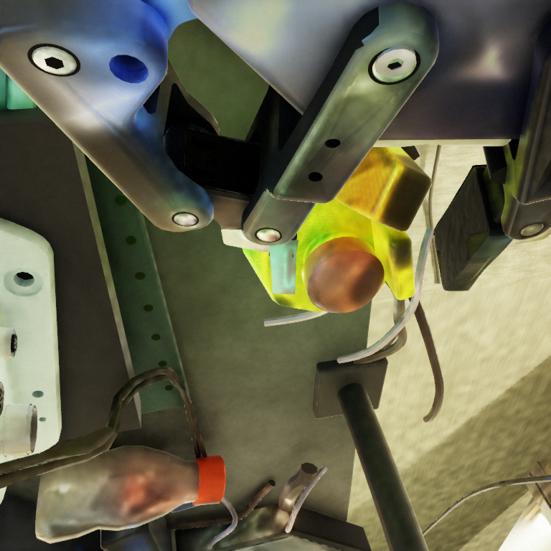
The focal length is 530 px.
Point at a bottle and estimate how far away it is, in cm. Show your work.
Pixel: (63, 495)
Opposite edges: (36, 504), (225, 468)
Apparent span = √((225 - 36)² + (504 - 468)²) = 192 px
Actual span ≈ 13.5 cm
Depth = focal length · actual span / apparent span = 530 · 13.5 / 192 = 37.3 cm
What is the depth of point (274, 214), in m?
0.112
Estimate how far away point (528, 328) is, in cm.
179.1
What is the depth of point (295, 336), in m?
0.390
